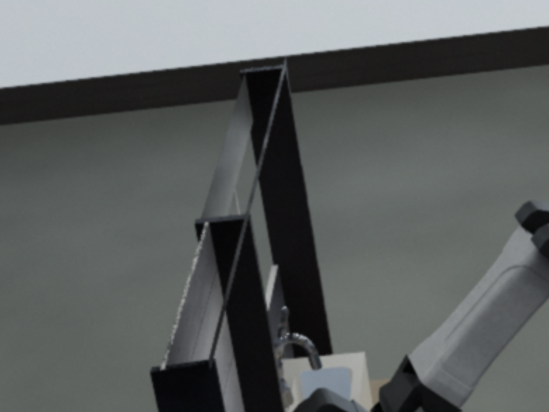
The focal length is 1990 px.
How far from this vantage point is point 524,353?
3690mm

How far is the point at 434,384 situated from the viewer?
1979 mm

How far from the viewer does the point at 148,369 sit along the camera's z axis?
152.35 inches

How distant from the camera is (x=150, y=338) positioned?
398.8cm

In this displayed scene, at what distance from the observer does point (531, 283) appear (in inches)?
77.17

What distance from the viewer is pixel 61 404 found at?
12.451ft
